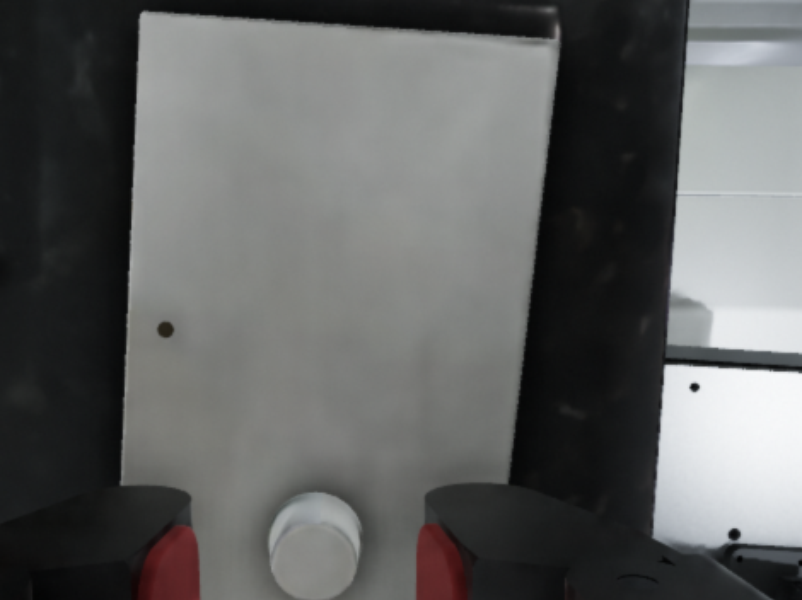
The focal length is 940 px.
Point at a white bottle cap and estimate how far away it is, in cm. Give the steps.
Location: (304, 548)
Opposite edges: (268, 547), (361, 547)
Size in the image = 361 - 268 = 93 px
Physical size ~ 2.3 cm
Distance = focal length * physical size / size in the image = 940 * 2.3 / 93 = 23.2 cm
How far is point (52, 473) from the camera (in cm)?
25.8
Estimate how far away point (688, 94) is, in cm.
123.4
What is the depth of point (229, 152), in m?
0.23
